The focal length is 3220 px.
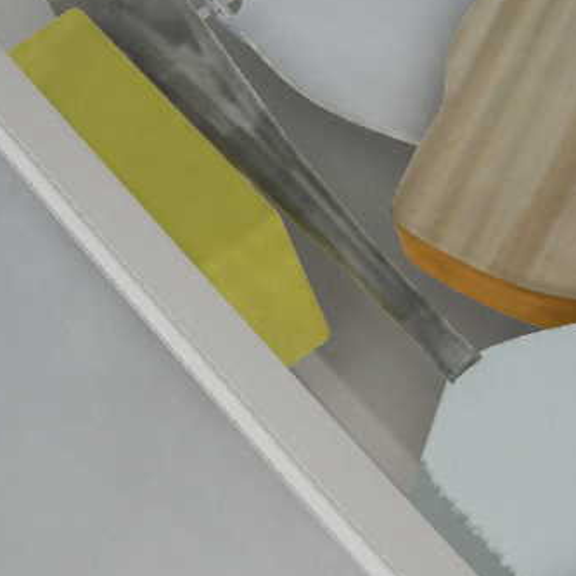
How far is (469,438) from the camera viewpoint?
0.43m

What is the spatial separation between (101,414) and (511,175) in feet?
0.23

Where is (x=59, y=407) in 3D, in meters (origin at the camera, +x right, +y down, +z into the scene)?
(-0.034, 0.018, 0.475)

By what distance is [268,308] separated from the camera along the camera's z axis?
1.473 ft

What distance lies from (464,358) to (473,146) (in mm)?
40

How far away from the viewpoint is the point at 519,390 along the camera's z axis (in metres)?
0.43

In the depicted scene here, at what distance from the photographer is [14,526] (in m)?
0.46

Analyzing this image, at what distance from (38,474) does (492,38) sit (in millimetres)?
92

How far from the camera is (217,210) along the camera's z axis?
44.3 centimetres

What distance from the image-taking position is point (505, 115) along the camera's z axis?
46.4 centimetres

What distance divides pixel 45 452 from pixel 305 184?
0.181 feet

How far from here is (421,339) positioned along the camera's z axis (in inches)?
17.31

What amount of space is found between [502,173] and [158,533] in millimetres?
71

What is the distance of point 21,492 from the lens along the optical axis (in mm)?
467

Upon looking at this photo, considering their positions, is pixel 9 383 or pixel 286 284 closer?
pixel 286 284

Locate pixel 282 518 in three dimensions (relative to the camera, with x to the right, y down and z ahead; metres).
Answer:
(-0.001, 0.032, 0.452)

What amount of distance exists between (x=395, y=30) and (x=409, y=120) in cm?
1.9

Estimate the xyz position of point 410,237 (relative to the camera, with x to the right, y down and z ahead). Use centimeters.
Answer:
(1.7, -0.7, 45.7)

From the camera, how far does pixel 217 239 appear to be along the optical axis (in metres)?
0.44
